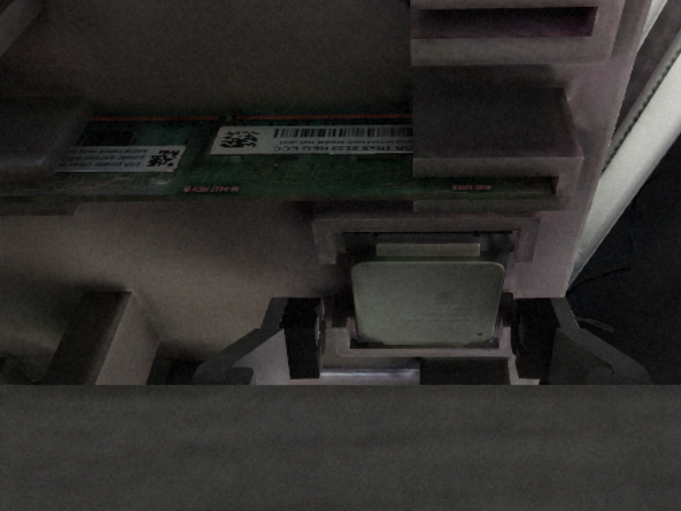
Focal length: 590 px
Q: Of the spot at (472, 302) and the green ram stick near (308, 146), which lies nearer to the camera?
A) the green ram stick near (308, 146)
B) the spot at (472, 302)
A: A
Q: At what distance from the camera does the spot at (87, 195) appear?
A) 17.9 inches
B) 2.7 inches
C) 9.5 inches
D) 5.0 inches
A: D
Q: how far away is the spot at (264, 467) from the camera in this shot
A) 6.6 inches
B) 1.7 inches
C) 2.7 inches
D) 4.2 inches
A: D
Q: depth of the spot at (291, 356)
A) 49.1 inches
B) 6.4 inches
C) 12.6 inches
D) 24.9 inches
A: B
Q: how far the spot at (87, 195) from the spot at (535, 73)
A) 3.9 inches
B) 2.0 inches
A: A
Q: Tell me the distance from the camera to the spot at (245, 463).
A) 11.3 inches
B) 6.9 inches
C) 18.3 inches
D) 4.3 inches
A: D
